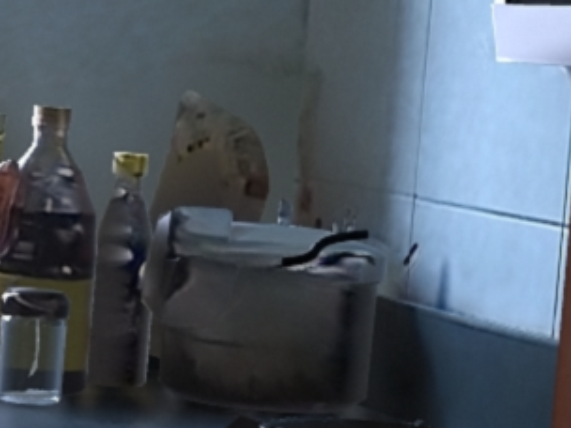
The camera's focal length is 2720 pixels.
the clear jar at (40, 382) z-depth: 2.74 metres
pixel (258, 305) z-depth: 2.82 metres
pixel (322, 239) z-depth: 2.82 metres
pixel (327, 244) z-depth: 2.82 metres
